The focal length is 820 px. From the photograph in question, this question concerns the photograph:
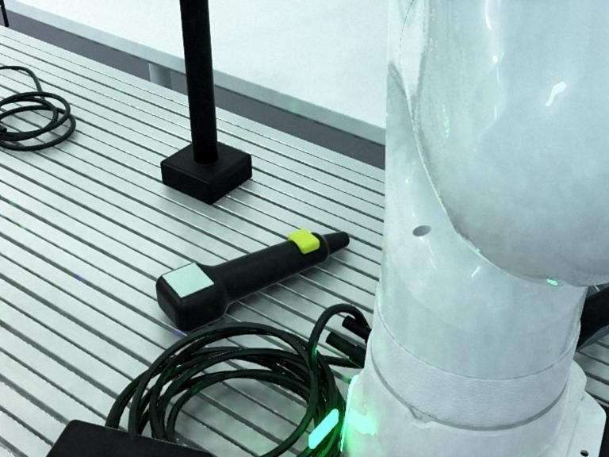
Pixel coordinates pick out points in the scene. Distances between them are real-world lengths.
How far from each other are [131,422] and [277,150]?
0.436 meters

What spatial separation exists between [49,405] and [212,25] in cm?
72.9

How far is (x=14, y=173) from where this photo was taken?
0.899m

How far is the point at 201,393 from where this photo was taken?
64.7 cm

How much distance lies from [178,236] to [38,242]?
0.133 metres

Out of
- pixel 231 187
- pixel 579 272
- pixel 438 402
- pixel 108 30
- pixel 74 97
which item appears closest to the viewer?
pixel 579 272

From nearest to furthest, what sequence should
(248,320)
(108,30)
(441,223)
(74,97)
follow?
(441,223) < (248,320) < (74,97) < (108,30)

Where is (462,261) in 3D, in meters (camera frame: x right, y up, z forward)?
(0.076, -0.016, 0.397)

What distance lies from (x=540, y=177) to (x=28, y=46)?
1024 mm

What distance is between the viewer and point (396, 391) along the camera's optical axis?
45.3cm

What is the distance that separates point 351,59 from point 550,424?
2.477 ft

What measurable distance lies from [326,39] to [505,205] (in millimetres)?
945

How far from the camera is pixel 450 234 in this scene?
0.403m

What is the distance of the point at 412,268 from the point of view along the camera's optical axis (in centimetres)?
41.1

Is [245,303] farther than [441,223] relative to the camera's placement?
Yes

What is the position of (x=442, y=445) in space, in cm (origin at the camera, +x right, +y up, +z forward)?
(7.5, -11.7, 44.7)

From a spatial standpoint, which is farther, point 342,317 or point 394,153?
point 342,317

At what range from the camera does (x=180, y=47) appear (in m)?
1.154

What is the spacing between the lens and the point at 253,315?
0.716 m

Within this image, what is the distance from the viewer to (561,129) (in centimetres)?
25.5

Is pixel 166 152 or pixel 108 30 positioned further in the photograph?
pixel 108 30

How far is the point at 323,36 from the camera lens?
1.185m

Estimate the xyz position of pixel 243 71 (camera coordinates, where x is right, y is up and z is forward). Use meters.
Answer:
(-0.081, 0.207, 1.092)
